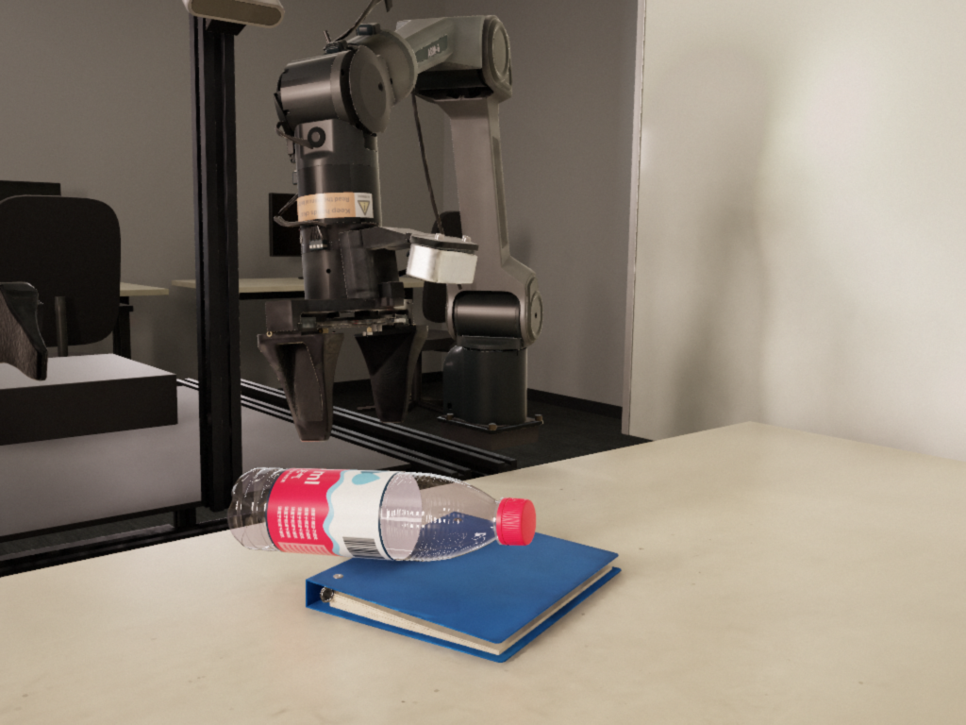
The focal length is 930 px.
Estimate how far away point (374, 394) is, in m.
0.70
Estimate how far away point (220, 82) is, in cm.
84.1
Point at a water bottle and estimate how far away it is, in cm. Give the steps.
Pixel: (435, 527)
Edge pixels: (364, 557), (367, 470)
Size in the image = √((367 − 364)² + (557 − 470)²) = 87 px
Physical size ≈ 6.1 cm
Distance from the camera = focal length × physical size ÷ size in the image = 930 × 6.1 ÷ 87 = 65.2 cm
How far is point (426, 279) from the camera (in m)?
0.60
